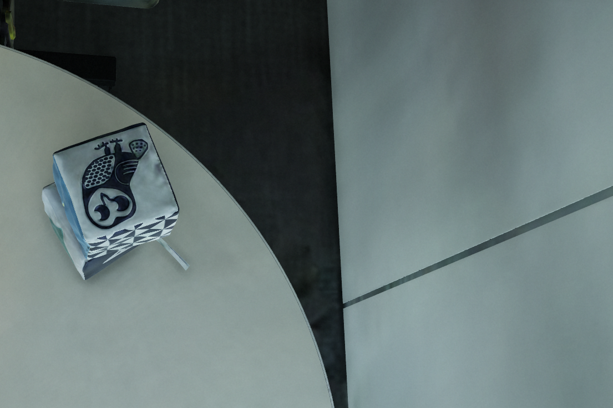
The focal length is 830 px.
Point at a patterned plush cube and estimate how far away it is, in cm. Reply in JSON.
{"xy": [107, 198], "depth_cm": 65.6}
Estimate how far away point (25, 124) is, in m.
0.815
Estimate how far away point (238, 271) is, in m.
0.838
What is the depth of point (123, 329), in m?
0.802
